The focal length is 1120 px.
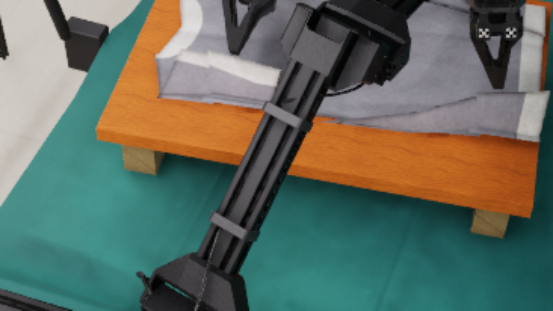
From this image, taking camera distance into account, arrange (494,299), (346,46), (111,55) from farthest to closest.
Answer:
1. (111,55)
2. (494,299)
3. (346,46)

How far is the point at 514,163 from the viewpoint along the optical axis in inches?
50.92

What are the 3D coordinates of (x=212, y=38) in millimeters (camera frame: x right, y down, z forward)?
(-81, -147, 1421)

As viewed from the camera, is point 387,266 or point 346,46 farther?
point 387,266

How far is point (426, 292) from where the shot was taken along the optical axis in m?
1.277

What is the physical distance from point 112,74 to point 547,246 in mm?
613

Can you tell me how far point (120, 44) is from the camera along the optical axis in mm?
1548

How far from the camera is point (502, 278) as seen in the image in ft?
4.238

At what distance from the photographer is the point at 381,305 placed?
1264 mm

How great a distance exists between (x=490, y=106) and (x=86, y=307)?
517 millimetres

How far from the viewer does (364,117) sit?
1.334 meters

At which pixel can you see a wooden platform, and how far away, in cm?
(410, 162), 129.2 cm

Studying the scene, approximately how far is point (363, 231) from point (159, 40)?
0.356 meters

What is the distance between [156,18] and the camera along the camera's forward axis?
1.450 m

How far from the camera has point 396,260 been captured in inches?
51.48

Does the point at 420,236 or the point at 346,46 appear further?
the point at 420,236

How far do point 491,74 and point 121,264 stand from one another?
0.482 meters

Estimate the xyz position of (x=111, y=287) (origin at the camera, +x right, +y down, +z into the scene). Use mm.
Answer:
(-187, 150, 1276)
